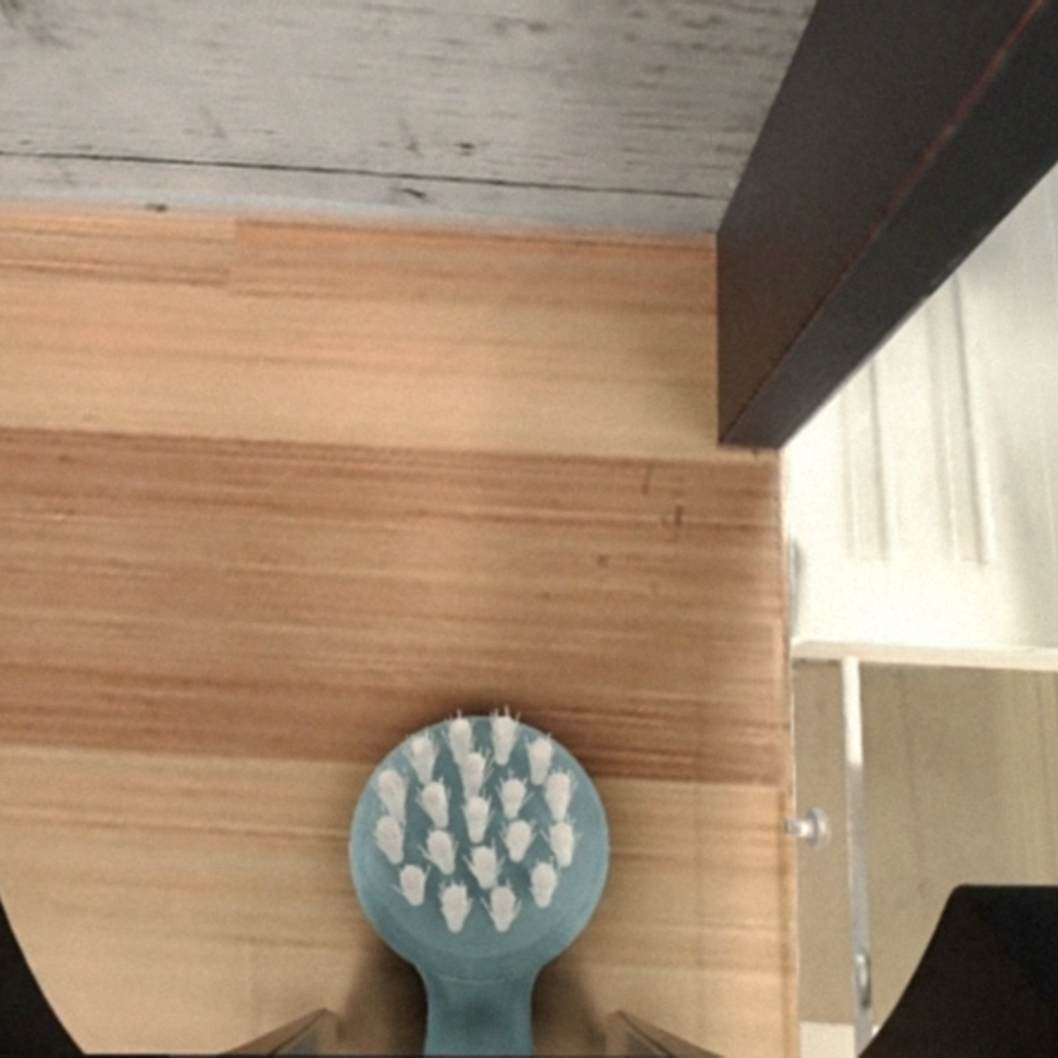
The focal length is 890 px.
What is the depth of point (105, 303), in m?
0.18
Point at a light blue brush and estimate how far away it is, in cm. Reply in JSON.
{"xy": [493, 799], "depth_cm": 14.8}
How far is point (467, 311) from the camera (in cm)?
18.4
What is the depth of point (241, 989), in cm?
15.3
